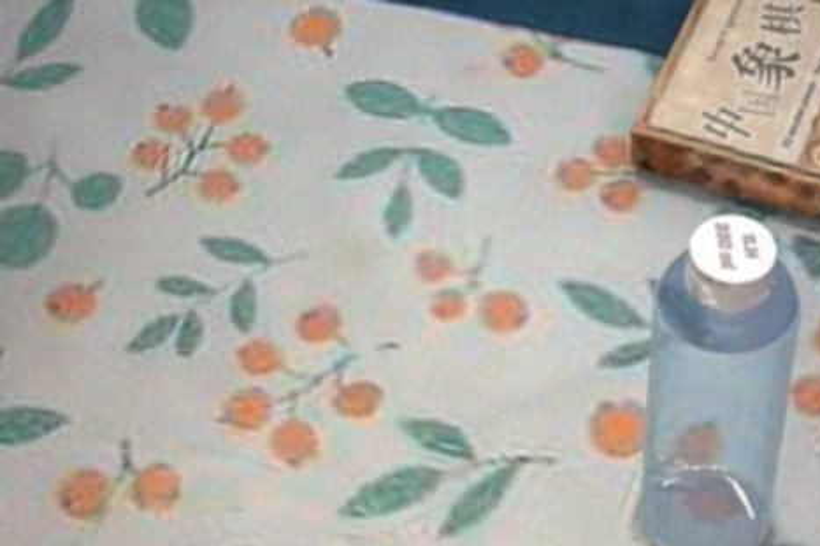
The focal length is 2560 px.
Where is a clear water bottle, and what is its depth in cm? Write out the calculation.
Position in the image: (719, 373)
Edges: (646, 402), (786, 418)
Size in pixels = √((786 - 646)² + (418 - 402)²) = 141 px
Physical size ≈ 5.2 cm
Depth = focal length × physical size / size in pixels = 2560 × 5.2 / 141 = 94.4 cm
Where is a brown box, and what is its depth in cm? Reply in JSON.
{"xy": [750, 118], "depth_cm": 112.3}
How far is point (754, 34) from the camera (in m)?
1.151
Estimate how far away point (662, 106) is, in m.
1.126
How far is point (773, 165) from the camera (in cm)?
110.7
